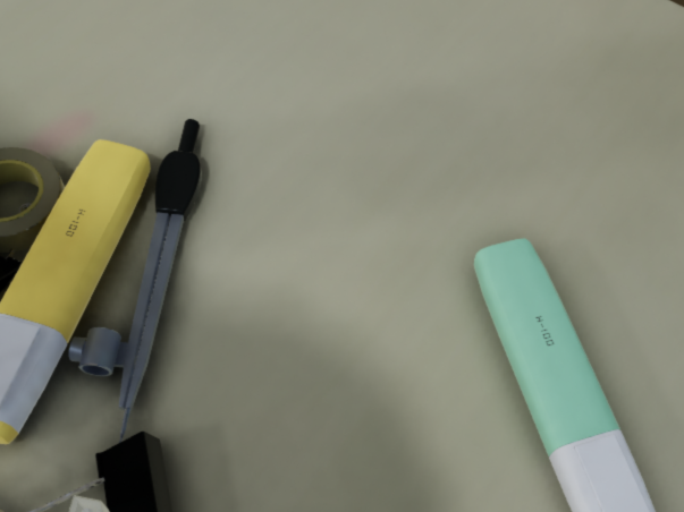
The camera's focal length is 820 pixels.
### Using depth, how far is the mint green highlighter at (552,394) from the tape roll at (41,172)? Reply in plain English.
The estimated distance from the tape roll at (41,172) to the mint green highlighter at (552,394) is 193 millimetres.

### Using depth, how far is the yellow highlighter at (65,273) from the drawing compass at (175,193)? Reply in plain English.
The estimated distance from the drawing compass at (175,193) to the yellow highlighter at (65,273) is 50 millimetres.

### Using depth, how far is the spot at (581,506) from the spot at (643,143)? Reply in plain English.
The estimated distance from the spot at (643,143) to the spot at (581,506) is 159 millimetres.

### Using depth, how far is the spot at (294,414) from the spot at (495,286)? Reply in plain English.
The estimated distance from the spot at (495,286) to the spot at (294,414) is 81 millimetres.

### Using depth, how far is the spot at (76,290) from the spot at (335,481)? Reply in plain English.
The estimated distance from the spot at (335,481) to the spot at (76,290) is 104 millimetres.

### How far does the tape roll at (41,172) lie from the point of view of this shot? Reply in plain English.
Relative to the camera, the tape roll at (41,172) sits at a depth of 297 millimetres.

